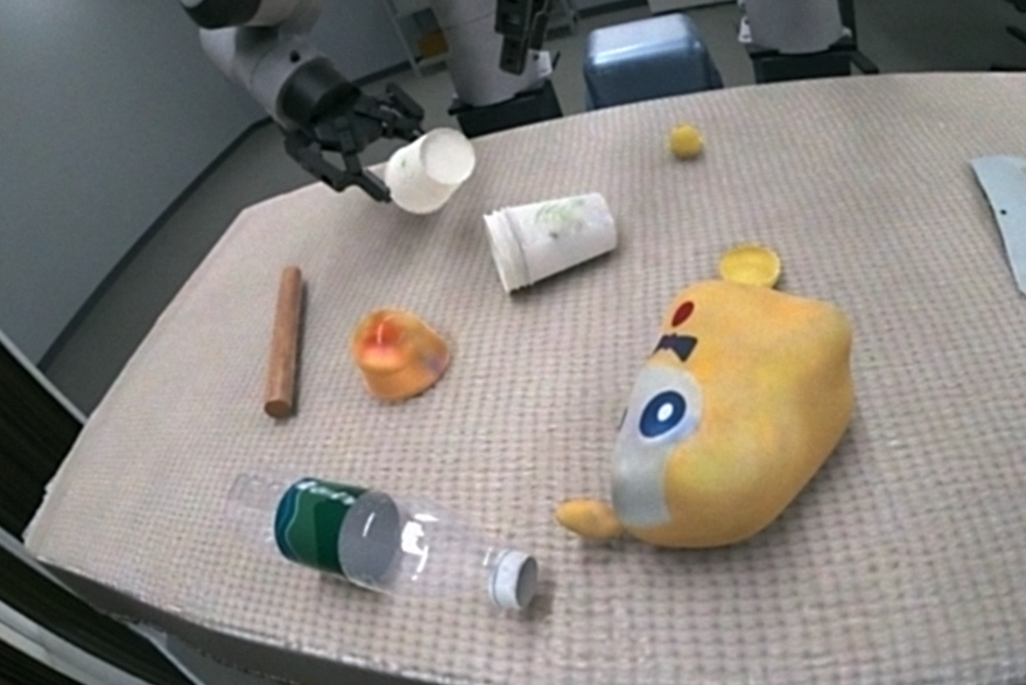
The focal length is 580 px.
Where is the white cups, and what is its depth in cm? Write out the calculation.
Location: (554, 229)
Endpoints: (555, 199), (574, 264)
Size in the image = √((574 − 555)² + (264 − 199)²) = 68 px
True size ≈ 5.8 cm
Distance = focal length × true size / size in the image = 580 × 5.8 / 68 = 49.5 cm
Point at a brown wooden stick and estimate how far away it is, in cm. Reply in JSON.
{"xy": [283, 344], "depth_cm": 55.7}
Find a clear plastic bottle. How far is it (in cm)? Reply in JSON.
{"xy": [286, 509], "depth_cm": 34.6}
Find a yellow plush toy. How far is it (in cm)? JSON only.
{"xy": [754, 372], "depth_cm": 24.4}
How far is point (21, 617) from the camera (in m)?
0.598
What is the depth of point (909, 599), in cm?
21.6
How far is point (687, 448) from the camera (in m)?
0.239
